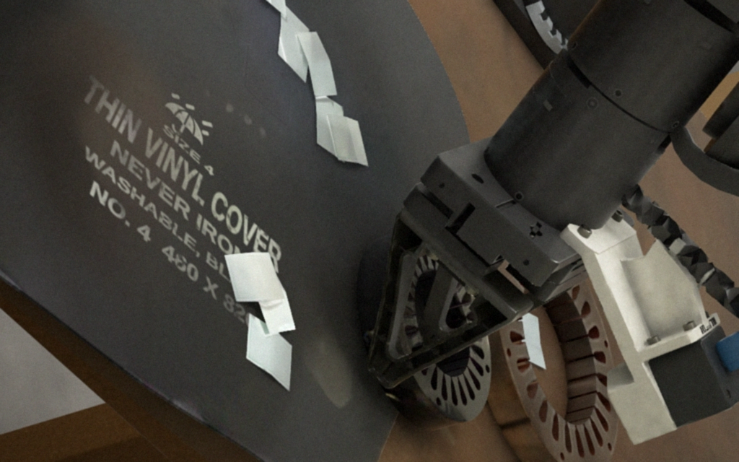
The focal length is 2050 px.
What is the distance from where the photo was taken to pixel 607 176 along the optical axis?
0.797 metres

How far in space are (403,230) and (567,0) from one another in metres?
0.321

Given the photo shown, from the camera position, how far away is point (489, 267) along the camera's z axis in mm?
800

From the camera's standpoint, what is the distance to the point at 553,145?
0.795 metres

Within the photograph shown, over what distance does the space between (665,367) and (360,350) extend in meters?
0.131

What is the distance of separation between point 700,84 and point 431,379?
0.593 ft

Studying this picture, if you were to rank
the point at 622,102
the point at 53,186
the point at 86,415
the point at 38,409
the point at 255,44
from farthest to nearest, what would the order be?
the point at 38,409 > the point at 86,415 > the point at 255,44 > the point at 622,102 > the point at 53,186

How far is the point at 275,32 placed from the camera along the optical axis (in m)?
0.872

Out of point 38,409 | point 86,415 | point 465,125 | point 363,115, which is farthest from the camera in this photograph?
point 38,409

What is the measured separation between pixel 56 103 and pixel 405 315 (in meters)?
0.214

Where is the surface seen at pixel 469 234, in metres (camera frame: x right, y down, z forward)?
(0.039, 0.001, 0.792)

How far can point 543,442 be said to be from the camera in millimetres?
958

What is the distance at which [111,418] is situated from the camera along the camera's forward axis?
163.5 cm

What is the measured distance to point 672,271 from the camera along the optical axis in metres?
0.810

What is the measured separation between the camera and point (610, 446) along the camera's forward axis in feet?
3.368

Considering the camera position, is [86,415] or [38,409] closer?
[86,415]

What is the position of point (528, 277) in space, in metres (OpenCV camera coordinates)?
(0.061, 0.018, 0.785)

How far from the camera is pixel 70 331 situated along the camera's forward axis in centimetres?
71.8

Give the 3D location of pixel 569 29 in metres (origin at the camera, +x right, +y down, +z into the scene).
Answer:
(0.109, -0.110, 1.116)

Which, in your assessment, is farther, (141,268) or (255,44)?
(255,44)

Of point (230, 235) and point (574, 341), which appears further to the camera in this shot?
point (574, 341)

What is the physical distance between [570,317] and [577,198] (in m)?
0.248

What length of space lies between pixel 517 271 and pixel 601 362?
0.250 m
